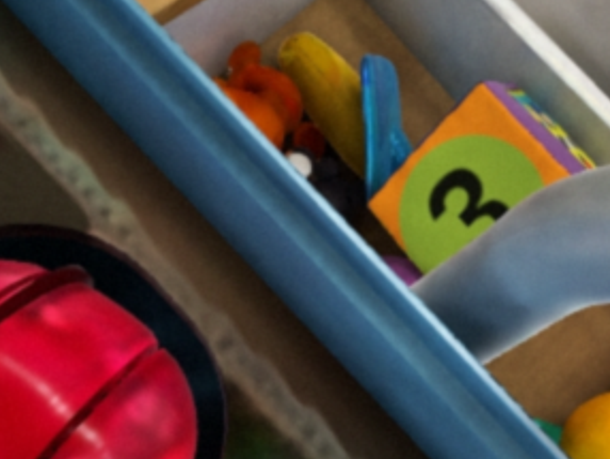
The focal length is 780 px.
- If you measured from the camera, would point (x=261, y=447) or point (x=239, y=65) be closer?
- Point (x=261, y=447), I think.
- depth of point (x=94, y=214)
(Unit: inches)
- 5.3 inches, roughly.
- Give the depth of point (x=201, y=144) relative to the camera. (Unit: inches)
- Estimated at 4.9 inches.
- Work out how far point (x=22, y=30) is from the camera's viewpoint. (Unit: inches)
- It's about 5.7 inches away.
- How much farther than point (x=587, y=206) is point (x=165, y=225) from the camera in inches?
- It's 1.4 inches farther away.
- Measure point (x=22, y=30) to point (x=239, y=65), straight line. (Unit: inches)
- It's about 10.1 inches.
